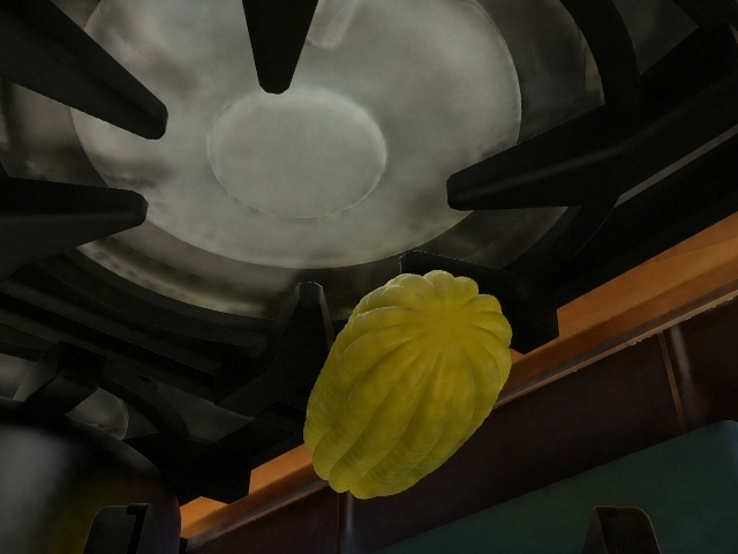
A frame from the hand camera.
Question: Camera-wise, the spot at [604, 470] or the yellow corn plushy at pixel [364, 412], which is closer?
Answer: yellow corn plushy at pixel [364, 412]

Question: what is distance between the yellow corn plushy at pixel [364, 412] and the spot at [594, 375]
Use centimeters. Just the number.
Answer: 12.0

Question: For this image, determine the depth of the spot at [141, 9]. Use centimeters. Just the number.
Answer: 13.1

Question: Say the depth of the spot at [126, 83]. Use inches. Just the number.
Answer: 4.9

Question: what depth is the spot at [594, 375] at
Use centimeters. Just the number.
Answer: 24.3

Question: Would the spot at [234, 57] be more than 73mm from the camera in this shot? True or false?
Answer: true

